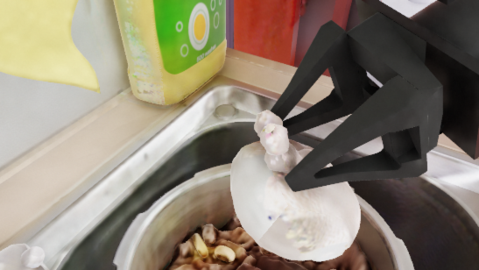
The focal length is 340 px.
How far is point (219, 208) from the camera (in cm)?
42.9
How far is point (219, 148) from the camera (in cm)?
46.2
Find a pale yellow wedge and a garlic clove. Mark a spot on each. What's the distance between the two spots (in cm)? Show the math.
Pale yellow wedge: pixel (200, 250), depth ≈ 39.2 cm
Garlic clove: pixel (227, 252), depth ≈ 38.8 cm
Gap in the image plane ≈ 3.2 cm
Depth gap = 39.2 - 38.8 = 0.4 cm
Straight-line distance = √(gap in the image plane² + depth gap²) = √(3.2² + 0.4²) = 3.2 cm
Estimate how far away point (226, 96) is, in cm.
45.8
